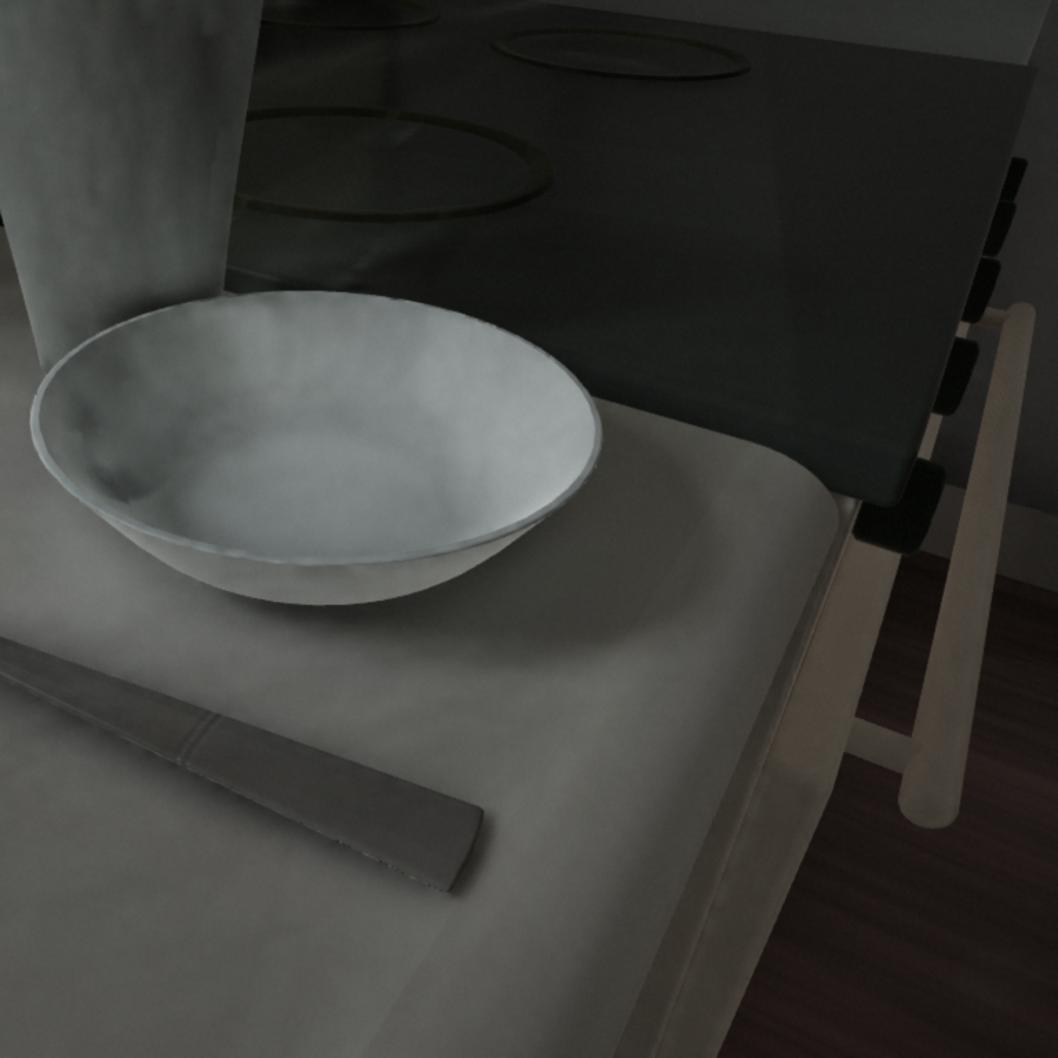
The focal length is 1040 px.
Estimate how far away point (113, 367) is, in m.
0.275
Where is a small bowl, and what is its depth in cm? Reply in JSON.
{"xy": [422, 480], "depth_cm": 27.9}
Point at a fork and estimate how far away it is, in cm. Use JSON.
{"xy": [149, 719], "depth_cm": 19.7}
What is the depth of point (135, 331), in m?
0.283
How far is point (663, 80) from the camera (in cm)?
72.2
